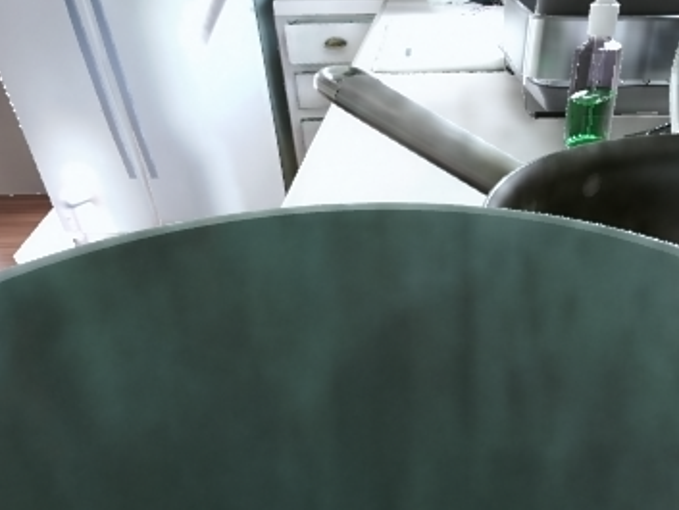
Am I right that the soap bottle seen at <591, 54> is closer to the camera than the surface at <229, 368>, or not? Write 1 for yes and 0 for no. 0
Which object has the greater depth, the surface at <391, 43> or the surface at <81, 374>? the surface at <391, 43>
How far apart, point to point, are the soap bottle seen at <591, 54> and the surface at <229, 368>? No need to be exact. 62 centimeters
